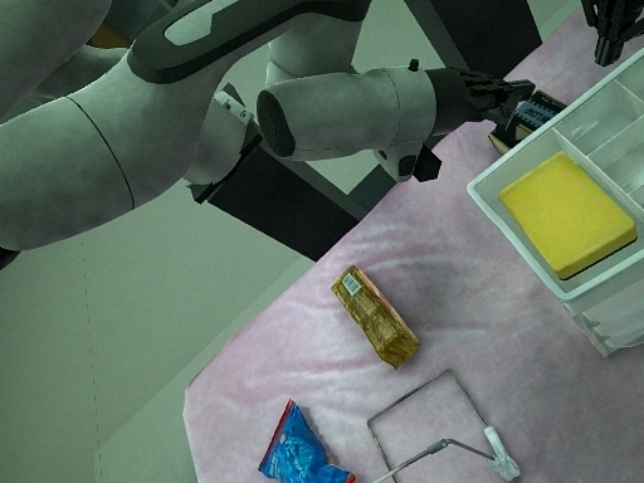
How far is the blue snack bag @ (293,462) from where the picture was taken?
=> 65.5 centimeters.
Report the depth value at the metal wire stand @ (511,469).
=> 52.4 centimeters.
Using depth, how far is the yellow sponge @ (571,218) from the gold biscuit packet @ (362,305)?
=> 36.6 centimeters.
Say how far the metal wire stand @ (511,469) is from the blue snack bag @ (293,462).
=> 29.1 centimeters.
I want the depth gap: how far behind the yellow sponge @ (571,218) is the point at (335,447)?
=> 31.3 centimeters.
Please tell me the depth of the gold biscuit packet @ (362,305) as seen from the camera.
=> 69.6 centimeters.
